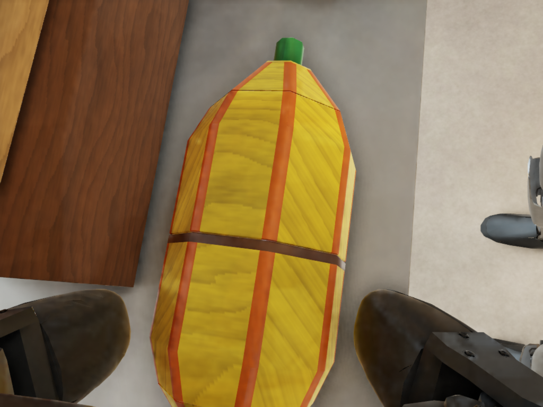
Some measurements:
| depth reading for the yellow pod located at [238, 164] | 101 millimeters |
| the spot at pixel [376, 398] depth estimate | 124 millimeters |
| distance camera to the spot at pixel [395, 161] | 139 millimeters |
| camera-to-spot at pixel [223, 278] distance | 96 millimeters |
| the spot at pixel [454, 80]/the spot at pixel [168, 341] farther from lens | the spot at pixel [454, 80] |
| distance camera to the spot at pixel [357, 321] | 108 millimeters |
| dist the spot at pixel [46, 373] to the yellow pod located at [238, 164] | 58 millimeters |
